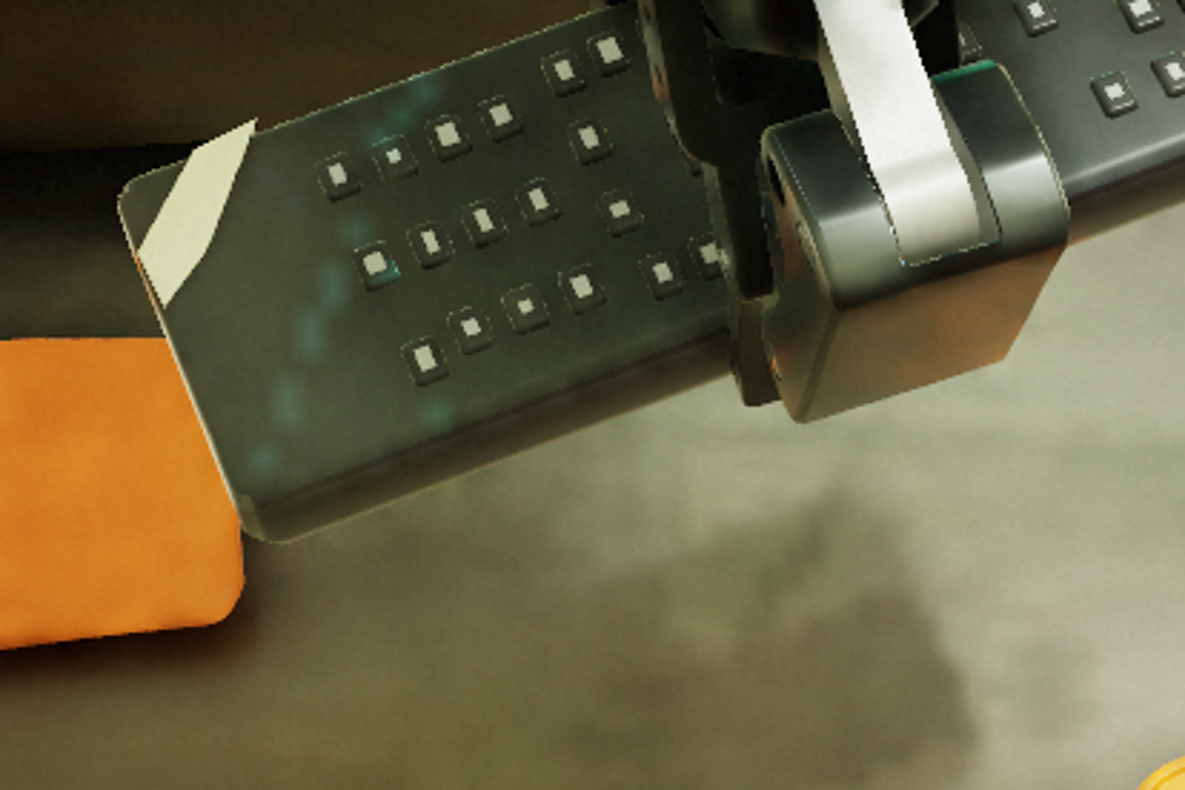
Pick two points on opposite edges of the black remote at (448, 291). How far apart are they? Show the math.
Real span ≈ 5.3 cm
Opposite edges: (372, 91), (511, 457)
Span in the image = √((511 − 372)² + (457 − 91)²) = 392 px
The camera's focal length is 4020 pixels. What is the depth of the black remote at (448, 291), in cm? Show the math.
Depth = focal length × real span ÷ span in the image = 4020 × 5.3 ÷ 392 = 54.4 cm
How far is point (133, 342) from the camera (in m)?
0.680
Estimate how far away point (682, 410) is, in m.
0.685
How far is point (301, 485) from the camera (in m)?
0.505
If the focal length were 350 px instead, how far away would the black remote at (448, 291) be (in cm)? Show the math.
Depth = focal length × real span ÷ span in the image = 350 × 5.3 ÷ 392 = 4.7 cm
